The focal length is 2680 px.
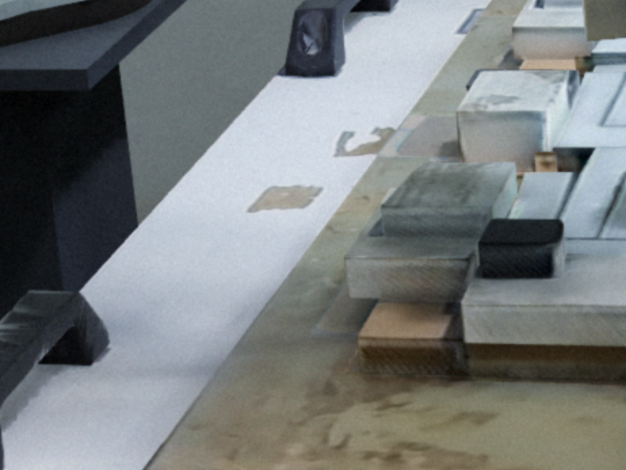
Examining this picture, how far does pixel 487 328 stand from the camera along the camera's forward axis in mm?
1034

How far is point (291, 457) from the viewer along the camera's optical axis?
99.6 cm

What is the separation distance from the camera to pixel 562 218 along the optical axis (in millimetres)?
1119

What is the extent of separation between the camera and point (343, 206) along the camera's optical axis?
4.080 feet

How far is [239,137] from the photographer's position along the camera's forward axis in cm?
138.6

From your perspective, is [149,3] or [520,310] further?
[149,3]

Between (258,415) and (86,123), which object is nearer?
(258,415)

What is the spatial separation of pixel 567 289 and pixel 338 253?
0.175 m

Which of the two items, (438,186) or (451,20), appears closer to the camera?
(438,186)

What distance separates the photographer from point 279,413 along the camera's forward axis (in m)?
1.033

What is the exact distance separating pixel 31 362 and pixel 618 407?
231 mm

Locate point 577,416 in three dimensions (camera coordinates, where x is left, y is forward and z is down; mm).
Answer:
(-99, 1007, 68)

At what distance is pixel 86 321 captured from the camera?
3.648 ft

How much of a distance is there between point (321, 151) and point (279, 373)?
11.82 inches

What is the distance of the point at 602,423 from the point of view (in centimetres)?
100.0

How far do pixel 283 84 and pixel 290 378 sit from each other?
0.425 m

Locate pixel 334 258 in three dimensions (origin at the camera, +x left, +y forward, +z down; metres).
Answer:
(-0.009, 1.183, 0.010)
